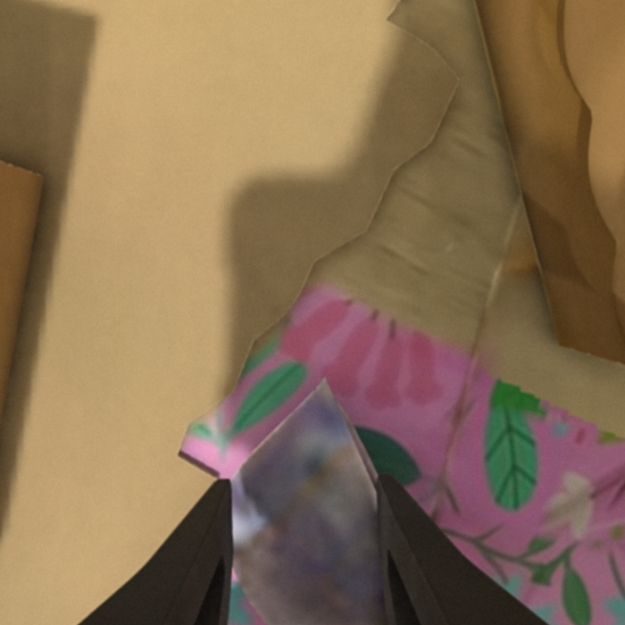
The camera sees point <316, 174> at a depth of 14 cm.
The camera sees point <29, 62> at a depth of 13 cm.
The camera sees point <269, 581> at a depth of 11 cm.
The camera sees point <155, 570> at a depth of 7 cm.
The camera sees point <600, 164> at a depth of 10 cm.
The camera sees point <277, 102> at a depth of 14 cm.
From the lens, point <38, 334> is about 14 cm away.
